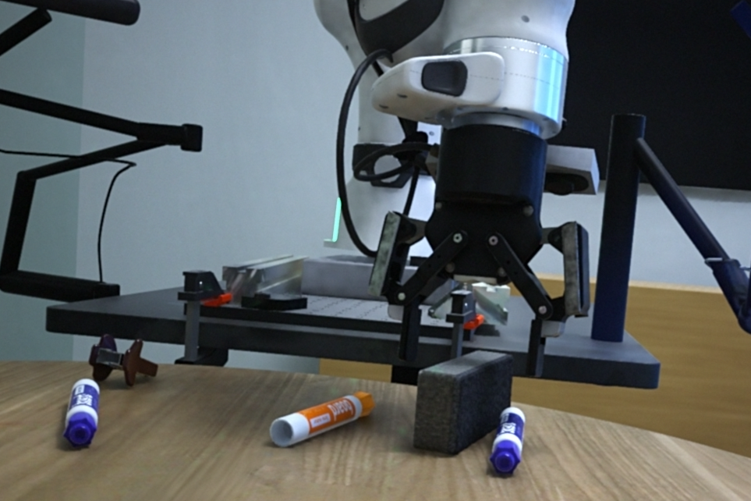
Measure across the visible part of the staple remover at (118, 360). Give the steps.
Real span ≈ 5.6 cm
Edge pixels: (89, 355), (158, 367)
Apparent span = √((158 − 89)² + (367 − 355)²) = 70 px
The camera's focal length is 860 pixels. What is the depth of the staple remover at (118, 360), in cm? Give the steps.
Depth = focal length × real span / apparent span = 860 × 5.6 / 70 = 68.8 cm
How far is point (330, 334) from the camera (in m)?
0.839
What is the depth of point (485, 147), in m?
0.564
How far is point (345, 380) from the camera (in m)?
0.763
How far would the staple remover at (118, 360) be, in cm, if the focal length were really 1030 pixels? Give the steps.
Depth = focal length × real span / apparent span = 1030 × 5.6 / 70 = 82.4 cm
